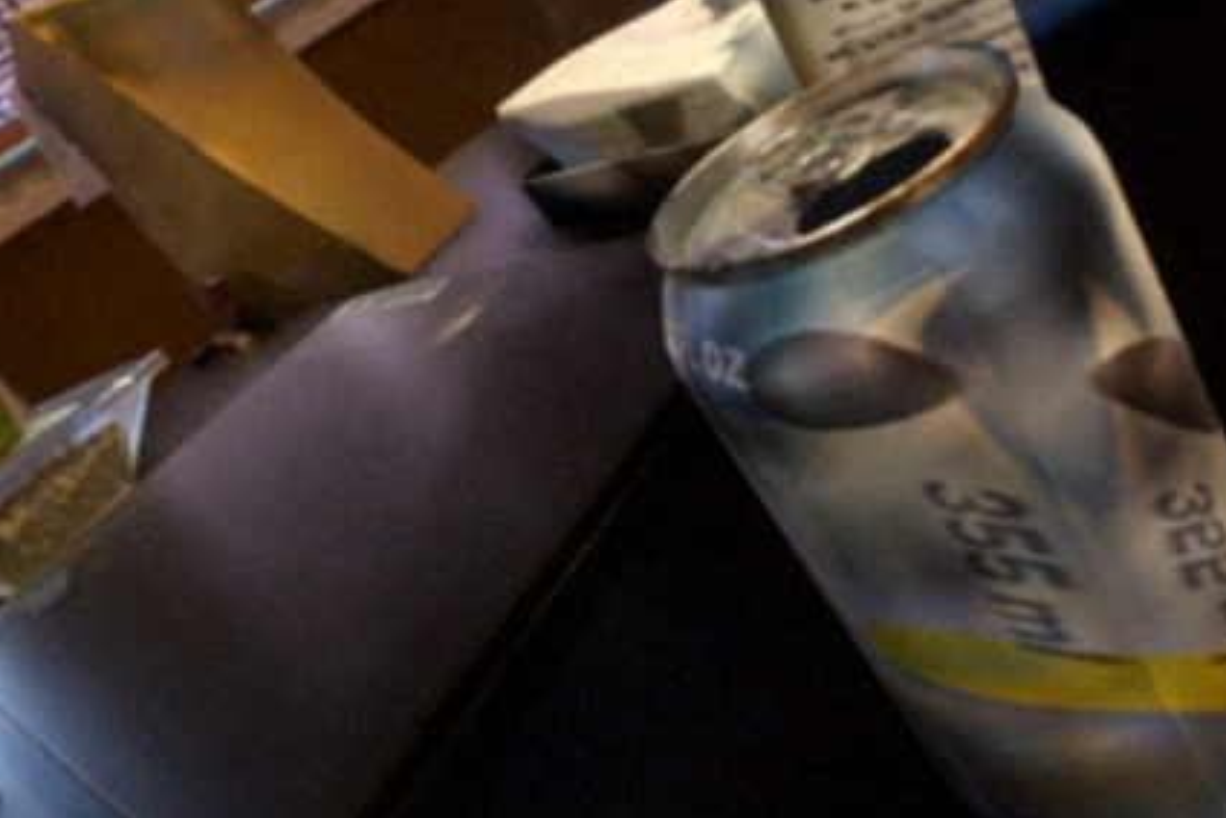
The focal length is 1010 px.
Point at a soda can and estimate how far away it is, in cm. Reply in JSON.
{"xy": [955, 316], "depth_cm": 11.4}
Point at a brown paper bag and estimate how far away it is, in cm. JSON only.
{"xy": [114, 62], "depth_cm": 63.5}
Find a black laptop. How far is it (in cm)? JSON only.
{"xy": [391, 608], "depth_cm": 29.8}
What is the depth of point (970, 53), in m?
0.14
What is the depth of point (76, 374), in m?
1.33
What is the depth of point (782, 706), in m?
0.22
